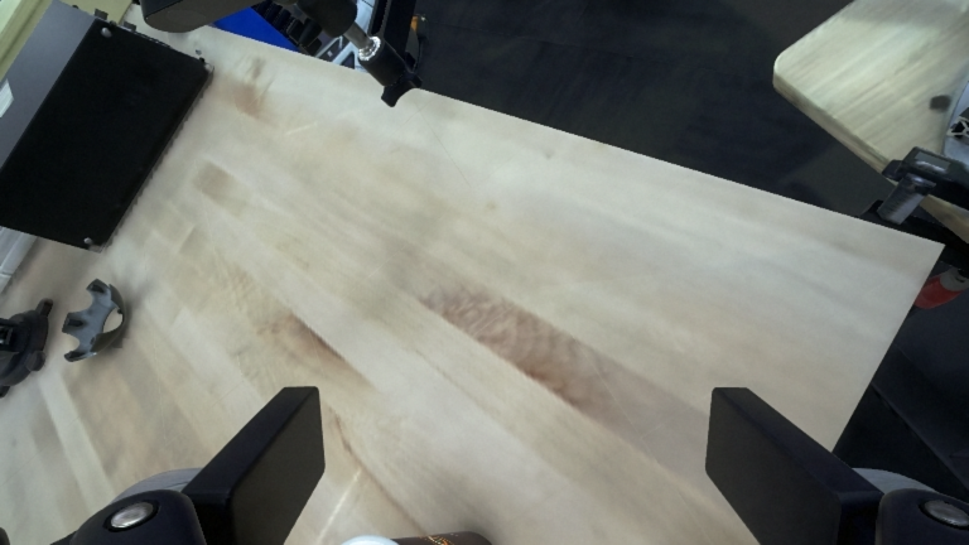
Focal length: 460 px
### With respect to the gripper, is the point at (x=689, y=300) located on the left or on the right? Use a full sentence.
For alignment with the point at (x=689, y=300), the direction of travel is right.

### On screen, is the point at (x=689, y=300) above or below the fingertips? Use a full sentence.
The point at (x=689, y=300) appears above the fingertips in the shot.

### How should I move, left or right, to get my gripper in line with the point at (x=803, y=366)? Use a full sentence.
The side of the gripper that the point at (x=803, y=366) is on is the right.

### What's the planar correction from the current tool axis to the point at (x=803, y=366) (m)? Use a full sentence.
The in-plane displacement from the gripper axis to the point at (x=803, y=366) amounts to 0.183 metres right and 0.053 metres down.

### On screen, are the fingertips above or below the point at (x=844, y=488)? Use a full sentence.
In the shot, the fingertips are above the point at (x=844, y=488).

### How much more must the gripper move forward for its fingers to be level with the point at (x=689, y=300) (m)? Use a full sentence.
The fingertips would draw even with the point at (x=689, y=300) after a forward move of 0.196 metres.

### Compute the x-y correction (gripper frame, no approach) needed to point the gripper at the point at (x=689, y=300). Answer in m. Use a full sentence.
The in-plane displacement from the gripper axis to the point at (x=689, y=300) amounts to 0.133 metres right and 0.024 metres down.

